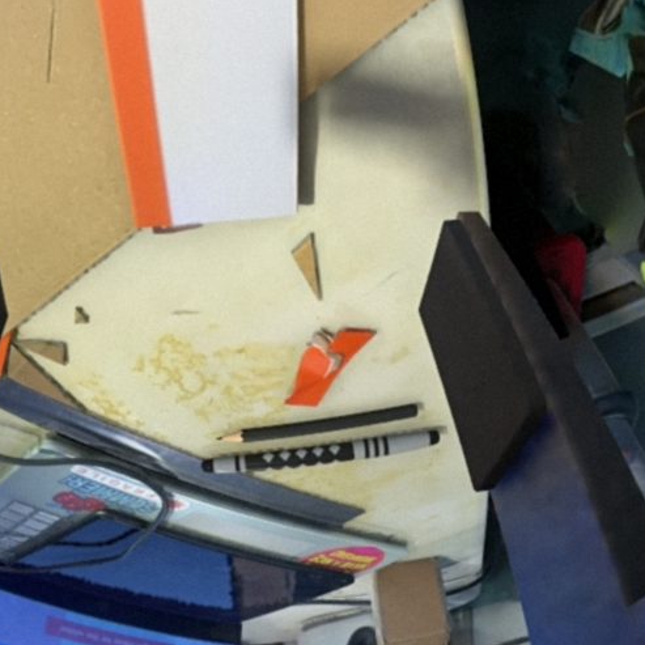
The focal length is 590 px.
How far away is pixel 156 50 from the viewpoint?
0.154m

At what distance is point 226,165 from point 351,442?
20.2cm

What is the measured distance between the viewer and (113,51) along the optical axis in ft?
0.497

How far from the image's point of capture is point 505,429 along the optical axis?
3.16 inches

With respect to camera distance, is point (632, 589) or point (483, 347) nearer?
point (632, 589)

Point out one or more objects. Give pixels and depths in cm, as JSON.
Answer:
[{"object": "small cardboard box", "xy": [402, 586], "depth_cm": 51.4}, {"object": "metal ruler", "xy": [305, 506], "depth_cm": 40.3}, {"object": "black tablet", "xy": [245, 585], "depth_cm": 46.9}]

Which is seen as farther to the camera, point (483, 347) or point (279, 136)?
point (279, 136)

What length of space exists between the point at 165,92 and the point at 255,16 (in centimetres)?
3.7

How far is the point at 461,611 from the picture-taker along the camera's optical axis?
0.726 m

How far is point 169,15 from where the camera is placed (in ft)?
0.482

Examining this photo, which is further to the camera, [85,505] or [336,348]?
[85,505]

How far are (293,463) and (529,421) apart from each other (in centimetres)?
27.3

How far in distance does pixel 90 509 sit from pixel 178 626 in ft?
0.835

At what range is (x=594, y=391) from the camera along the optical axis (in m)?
0.871

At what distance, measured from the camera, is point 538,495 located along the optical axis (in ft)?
0.250

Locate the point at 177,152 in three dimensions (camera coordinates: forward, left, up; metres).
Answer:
(0.182, 0.047, 0.055)

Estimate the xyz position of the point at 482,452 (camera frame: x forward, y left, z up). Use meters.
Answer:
(0.088, -0.024, -0.020)

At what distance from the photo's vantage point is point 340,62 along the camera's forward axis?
173 millimetres
